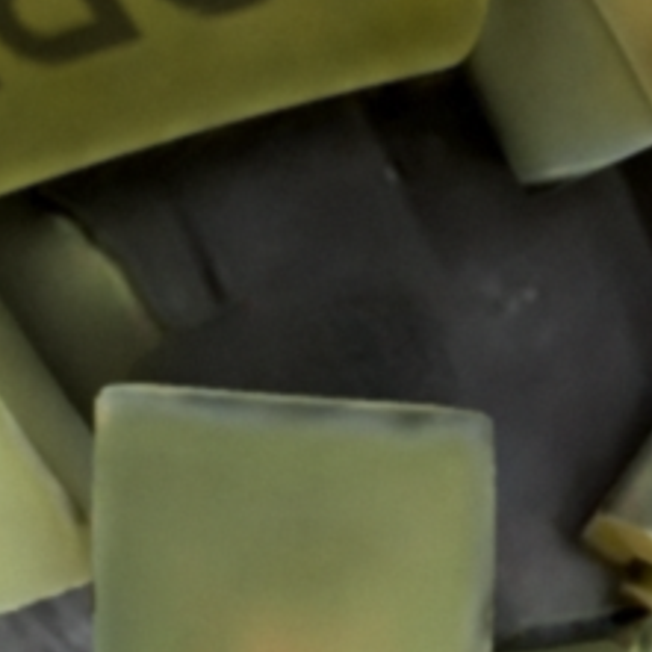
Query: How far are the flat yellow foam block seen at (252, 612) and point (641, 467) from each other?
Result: 10.3 cm
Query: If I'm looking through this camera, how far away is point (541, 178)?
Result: 12.3 cm
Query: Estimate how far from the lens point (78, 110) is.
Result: 7.9 cm
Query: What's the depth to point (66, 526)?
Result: 8.1 cm
